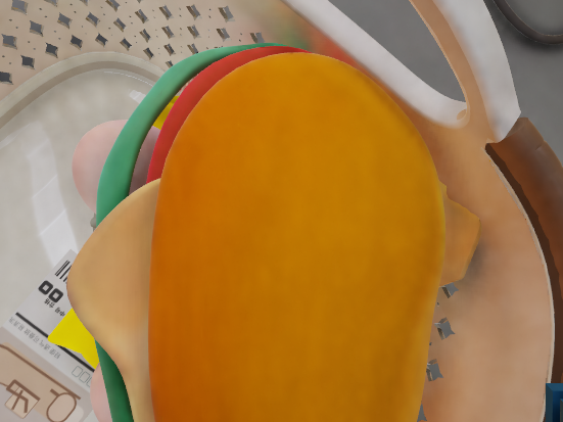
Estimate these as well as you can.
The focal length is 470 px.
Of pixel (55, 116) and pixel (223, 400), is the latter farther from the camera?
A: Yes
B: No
B
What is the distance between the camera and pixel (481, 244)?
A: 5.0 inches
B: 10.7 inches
A
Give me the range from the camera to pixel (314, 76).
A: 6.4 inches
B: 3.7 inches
B
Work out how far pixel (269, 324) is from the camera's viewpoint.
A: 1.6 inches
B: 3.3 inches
B
